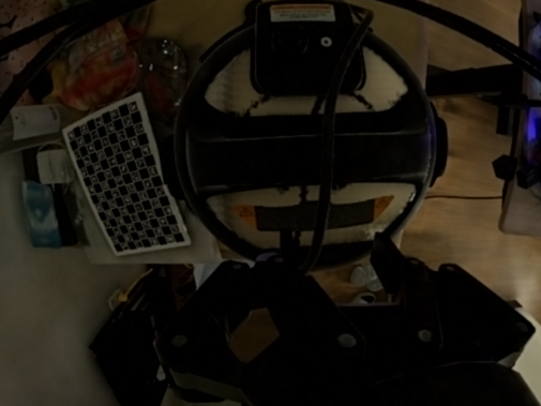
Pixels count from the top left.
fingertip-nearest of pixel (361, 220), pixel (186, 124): Pixel (361, 220)
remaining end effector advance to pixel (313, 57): 6.1 centimetres
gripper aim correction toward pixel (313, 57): Left by 0.8 centimetres; up by 12.6 centimetres
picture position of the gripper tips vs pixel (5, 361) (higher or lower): Higher
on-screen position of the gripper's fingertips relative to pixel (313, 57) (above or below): Below
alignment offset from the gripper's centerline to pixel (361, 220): Right by 3.9 centimetres; down by 1.1 centimetres
